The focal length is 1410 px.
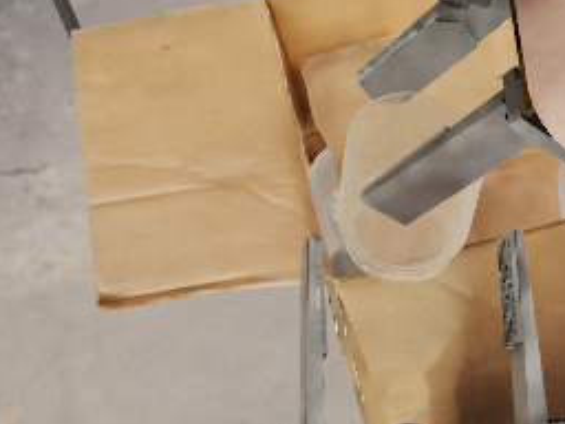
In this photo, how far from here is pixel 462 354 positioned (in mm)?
790

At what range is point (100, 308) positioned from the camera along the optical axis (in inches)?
32.91

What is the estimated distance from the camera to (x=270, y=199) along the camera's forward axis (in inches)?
34.61

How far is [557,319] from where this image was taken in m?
0.793

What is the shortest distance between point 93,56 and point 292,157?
16.5 centimetres

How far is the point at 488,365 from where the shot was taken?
0.782m

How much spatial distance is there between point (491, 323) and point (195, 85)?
0.272 meters

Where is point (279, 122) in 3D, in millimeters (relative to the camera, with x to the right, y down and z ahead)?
(-2, -58, 920)

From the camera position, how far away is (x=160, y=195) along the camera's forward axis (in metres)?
0.885

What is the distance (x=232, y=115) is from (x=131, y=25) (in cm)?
11.4

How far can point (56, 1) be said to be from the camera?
2.265 m

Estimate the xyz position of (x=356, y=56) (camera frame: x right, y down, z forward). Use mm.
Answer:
(54, -114, 1040)

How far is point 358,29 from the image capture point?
1.035 m

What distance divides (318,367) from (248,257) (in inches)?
10.01

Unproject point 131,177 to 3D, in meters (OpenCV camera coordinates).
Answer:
(-0.093, -0.021, 0.895)

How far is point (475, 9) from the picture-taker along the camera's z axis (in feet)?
1.894
